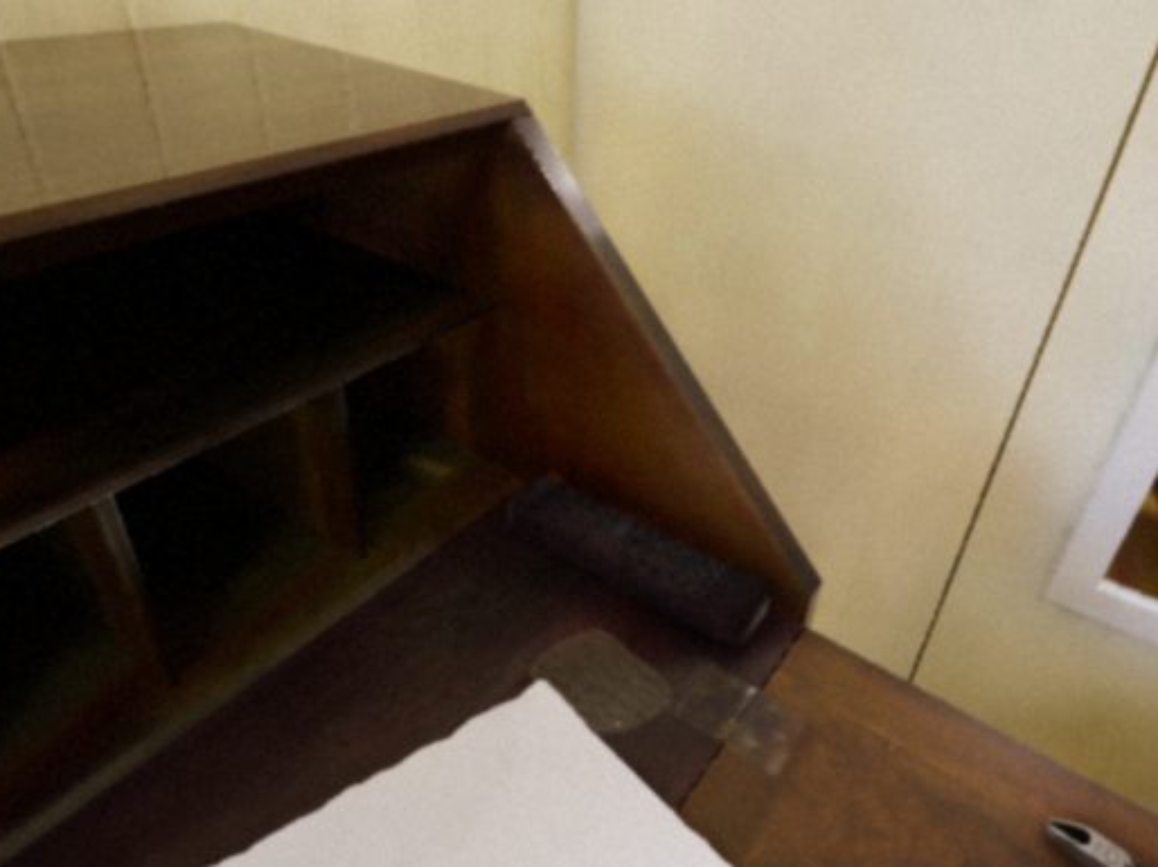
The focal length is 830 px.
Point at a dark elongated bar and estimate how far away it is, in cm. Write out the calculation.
Pixel: (571, 516)
Edges: (621, 587), (652, 527)
Size in the image = √((652 − 621)² + (587 − 527)²) = 68 px
True size ≈ 4.5 cm
Depth = focal length × true size ÷ size in the image = 830 × 4.5 ÷ 68 = 54.9 cm
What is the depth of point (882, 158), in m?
0.804
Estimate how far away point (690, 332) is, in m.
1.025
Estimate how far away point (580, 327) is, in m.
0.502
